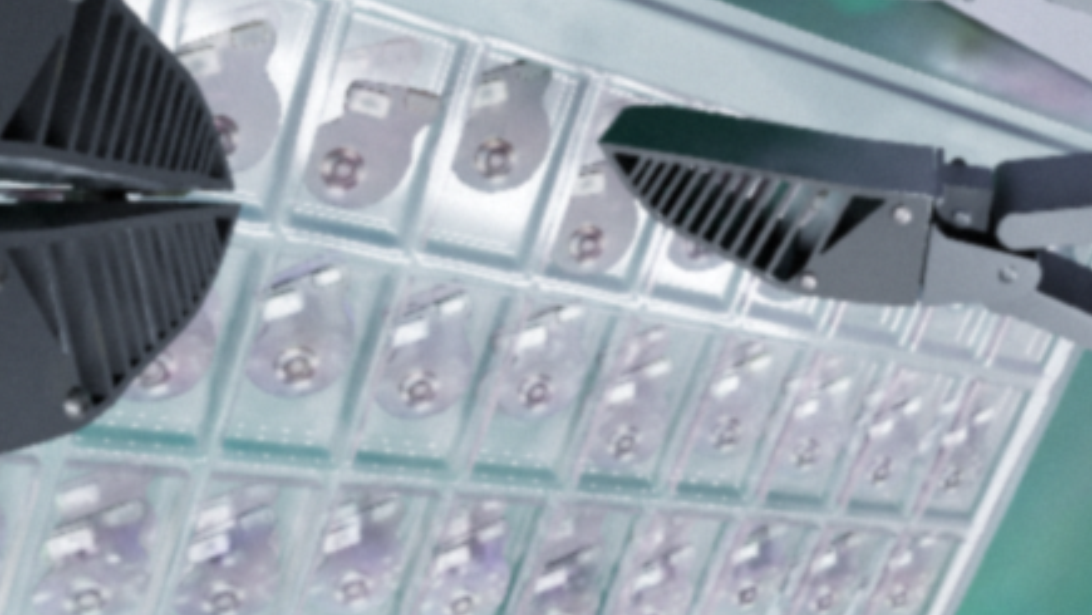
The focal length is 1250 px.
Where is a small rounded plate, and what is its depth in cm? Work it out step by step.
Location: (345, 164)
Endpoints: (332, 205), (398, 85)
Apparent span = sqrt((398 - 332)**2 + (205 - 85)**2) = 137 px
Real span ~ 2.6 cm
Depth = focal length * real span / apparent span = 1250 * 2.6 / 137 = 23.7 cm
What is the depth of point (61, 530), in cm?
23.7
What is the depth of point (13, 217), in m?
0.146
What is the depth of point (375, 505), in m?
0.266
